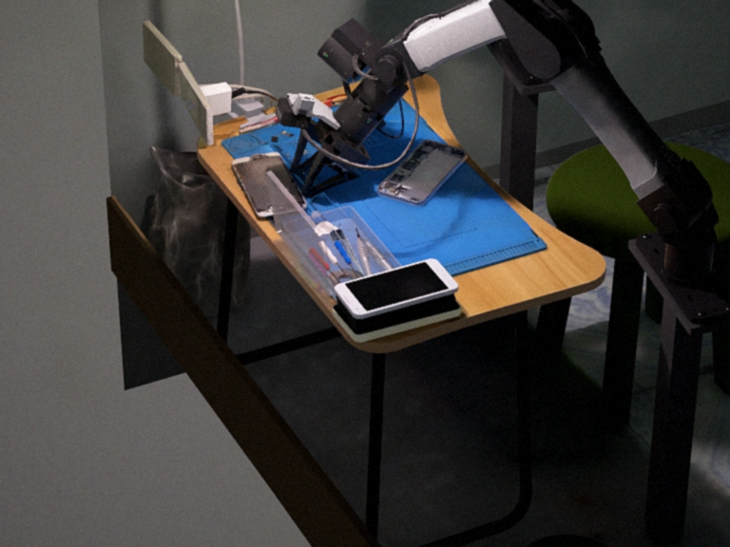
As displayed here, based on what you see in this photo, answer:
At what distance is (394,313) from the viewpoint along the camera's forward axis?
3.36 m

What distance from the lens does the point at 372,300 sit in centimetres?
335.9

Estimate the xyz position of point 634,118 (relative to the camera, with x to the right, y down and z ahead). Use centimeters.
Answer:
(34.8, -20.1, 336.5)

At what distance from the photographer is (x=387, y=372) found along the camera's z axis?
13.187 feet

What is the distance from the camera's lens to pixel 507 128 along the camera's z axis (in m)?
4.00

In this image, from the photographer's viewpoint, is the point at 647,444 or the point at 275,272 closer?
the point at 647,444

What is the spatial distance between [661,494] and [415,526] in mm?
354

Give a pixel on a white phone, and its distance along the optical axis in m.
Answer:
[427,273], 3.409 m

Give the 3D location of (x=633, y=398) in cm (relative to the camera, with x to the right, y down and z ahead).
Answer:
(41.1, 19.1, 398.5)

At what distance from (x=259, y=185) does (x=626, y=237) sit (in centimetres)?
54.7

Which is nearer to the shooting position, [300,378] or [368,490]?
[368,490]

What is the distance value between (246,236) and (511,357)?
18.02 inches

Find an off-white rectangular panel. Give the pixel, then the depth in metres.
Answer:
(168,64), 3.719 metres

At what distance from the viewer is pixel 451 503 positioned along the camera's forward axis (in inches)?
148.10

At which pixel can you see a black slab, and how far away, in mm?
[427,311], 3383 mm

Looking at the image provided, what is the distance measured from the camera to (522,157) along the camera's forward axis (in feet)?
13.19

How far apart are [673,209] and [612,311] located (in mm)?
515

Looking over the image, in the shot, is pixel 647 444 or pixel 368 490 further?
pixel 647 444

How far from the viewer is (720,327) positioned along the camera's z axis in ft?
11.08

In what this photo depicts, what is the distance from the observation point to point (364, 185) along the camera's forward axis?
3.65 m
